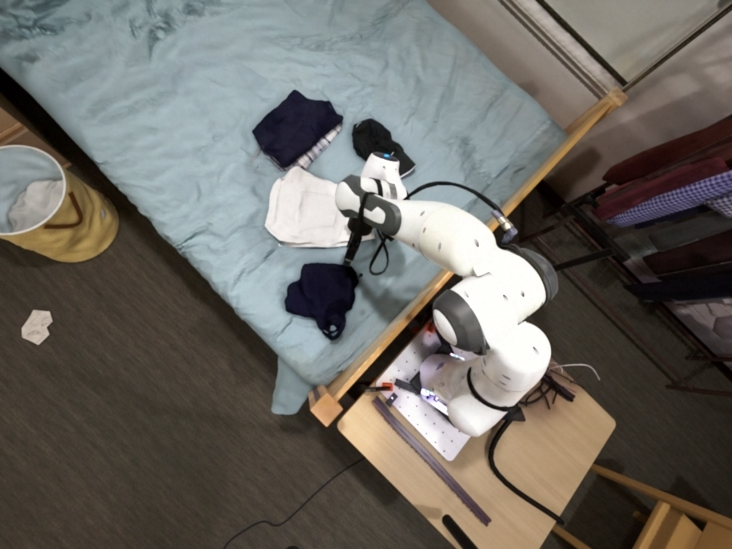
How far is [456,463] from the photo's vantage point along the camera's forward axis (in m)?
1.156

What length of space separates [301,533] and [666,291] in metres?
2.163

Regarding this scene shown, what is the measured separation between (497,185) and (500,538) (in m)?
1.221

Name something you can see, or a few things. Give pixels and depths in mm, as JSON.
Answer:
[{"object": "laundry hamper", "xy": [32, 211], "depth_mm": 1607}, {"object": "dark navy garment", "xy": [324, 299], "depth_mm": 1146}]

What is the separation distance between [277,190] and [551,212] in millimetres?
1827

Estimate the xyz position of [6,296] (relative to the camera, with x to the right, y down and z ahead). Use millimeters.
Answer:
(-1728, 106, 1696)

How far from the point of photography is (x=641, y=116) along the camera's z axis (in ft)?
5.377

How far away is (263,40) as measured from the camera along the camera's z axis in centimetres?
132.1

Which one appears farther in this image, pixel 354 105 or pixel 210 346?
pixel 210 346

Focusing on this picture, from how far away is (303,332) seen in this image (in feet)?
3.765

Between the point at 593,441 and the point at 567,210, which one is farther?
the point at 593,441

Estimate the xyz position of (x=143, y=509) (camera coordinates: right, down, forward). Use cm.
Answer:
(-102.7, 108.6, 163.4)

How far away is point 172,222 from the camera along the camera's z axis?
1.131m

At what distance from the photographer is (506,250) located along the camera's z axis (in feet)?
1.966

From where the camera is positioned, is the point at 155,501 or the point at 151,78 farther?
the point at 155,501

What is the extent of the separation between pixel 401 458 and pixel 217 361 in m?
1.118

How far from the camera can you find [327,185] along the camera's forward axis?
125.7 cm

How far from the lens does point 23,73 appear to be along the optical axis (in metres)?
1.157
